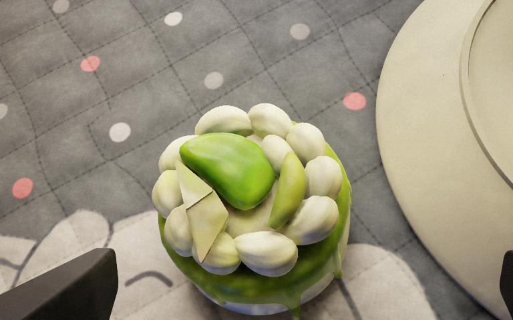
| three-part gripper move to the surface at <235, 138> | left 2 cm; up 2 cm; forward 5 cm |
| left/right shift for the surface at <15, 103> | left 13 cm |
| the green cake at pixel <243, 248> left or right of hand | left |
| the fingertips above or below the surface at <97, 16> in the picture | below |
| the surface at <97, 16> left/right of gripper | left |
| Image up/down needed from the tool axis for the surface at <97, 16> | up |
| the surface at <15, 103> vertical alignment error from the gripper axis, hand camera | up 1 cm |
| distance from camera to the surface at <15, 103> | 24 cm |
